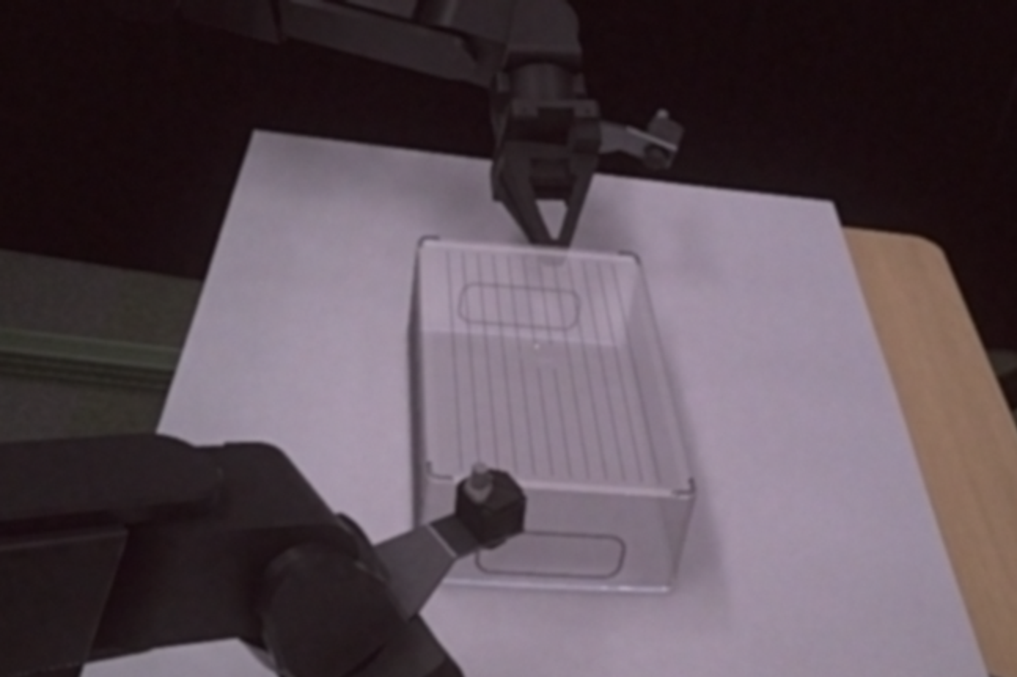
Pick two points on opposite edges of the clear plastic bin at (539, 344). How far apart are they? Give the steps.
Real span ≈ 16.7 cm
Edges: (407, 409), (680, 418)
Span in the image = √((680 - 407)² + (418 - 409)²) = 273 px
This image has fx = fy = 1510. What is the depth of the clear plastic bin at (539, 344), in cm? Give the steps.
Depth = focal length · real span / span in the image = 1510 · 16.7 / 273 = 92.4 cm
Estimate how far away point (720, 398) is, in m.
1.049
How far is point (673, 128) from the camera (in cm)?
111.1
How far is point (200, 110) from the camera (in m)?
2.066
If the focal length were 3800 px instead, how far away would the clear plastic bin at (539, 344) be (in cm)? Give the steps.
Depth = focal length · real span / span in the image = 3800 · 16.7 / 273 = 232.5 cm
